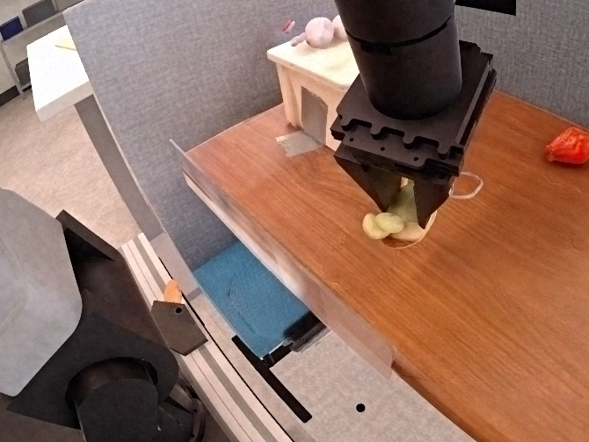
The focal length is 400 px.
Question: What is the distance between the camera and the pale pink plush toy at 323,27?
A) 419 mm
B) 99 mm
C) 160 mm
D) 259 mm
Answer: A

Question: Give me the direct distance from point 413,372 to point 415,12.
A) 131 mm
B) 236 mm
Answer: B

Question: Answer this for the image: point 413,372 closer to the camera than point 464,249?
A) Yes
B) No
Answer: A

Question: Estimate the distance from the camera to point 512,365.
A) 547 mm
B) 252 mm
C) 1188 mm
Answer: B

